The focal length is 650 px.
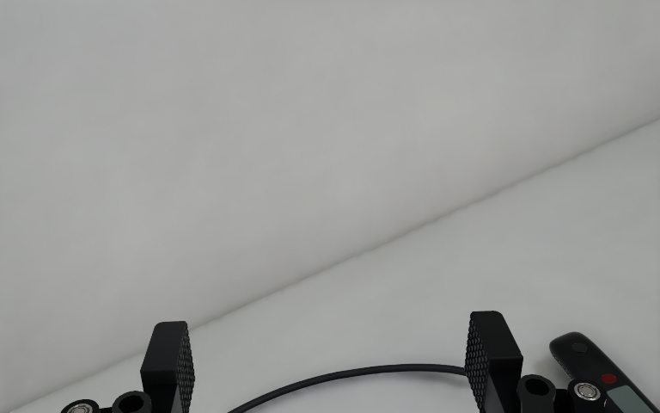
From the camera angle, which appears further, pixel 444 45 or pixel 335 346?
pixel 444 45

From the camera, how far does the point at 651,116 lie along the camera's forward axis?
2.168 feet

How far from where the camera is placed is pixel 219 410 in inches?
15.64

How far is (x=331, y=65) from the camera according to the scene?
482mm

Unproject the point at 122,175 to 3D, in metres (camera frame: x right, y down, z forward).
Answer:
(-0.139, -0.021, 0.434)

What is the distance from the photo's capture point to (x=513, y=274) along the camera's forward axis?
0.465 metres

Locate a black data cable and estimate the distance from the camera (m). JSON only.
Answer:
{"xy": [418, 368], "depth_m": 0.383}

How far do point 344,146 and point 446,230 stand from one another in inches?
4.61

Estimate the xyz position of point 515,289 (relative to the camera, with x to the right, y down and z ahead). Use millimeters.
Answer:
(128, 57, 447)

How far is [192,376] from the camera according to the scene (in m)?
0.159

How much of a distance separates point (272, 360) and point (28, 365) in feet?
0.547

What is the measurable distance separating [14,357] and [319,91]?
28.1 cm

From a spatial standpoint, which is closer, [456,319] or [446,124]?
[456,319]

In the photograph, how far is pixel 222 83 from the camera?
0.448 meters

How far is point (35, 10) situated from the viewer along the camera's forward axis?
385mm

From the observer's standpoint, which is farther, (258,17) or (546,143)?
(546,143)

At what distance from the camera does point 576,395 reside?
133 mm

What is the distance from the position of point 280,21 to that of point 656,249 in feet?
1.013
